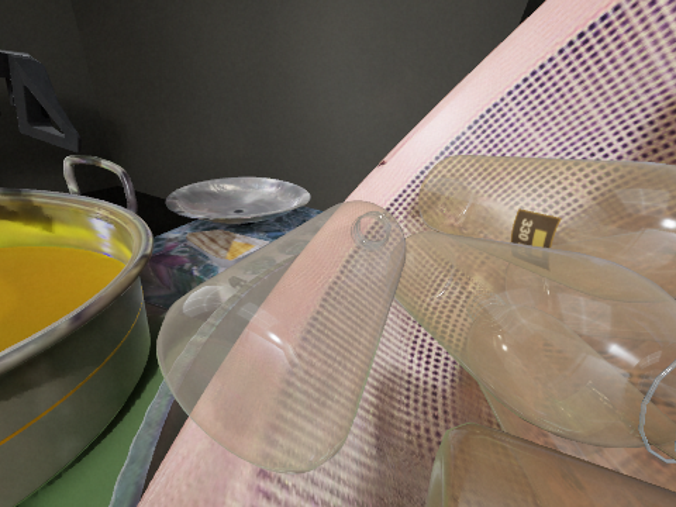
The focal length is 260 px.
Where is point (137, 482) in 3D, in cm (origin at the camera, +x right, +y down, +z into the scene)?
(-6.0, 6.8, 7.7)

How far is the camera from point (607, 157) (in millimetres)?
197

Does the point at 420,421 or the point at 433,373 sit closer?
the point at 420,421

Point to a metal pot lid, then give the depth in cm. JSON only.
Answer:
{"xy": [272, 199], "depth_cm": 58.5}

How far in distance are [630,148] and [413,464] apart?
0.847ft

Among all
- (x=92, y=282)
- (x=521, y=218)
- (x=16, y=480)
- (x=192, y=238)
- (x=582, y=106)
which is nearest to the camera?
(x=521, y=218)

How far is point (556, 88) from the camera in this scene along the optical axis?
19.5 cm

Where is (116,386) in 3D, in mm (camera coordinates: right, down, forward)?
(-169, 102, 198)

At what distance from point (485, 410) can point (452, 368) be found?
0.100 feet

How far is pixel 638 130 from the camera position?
0.184m

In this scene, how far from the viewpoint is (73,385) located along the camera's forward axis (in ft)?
0.529

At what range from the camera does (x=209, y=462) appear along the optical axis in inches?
3.20

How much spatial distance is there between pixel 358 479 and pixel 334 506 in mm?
20

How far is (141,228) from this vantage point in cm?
23.0

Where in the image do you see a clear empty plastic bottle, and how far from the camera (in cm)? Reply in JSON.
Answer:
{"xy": [241, 349], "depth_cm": 5.7}

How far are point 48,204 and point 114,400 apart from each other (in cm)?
20.7

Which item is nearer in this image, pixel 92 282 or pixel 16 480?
pixel 16 480

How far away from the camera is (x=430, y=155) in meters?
0.232

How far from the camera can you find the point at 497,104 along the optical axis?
0.695ft
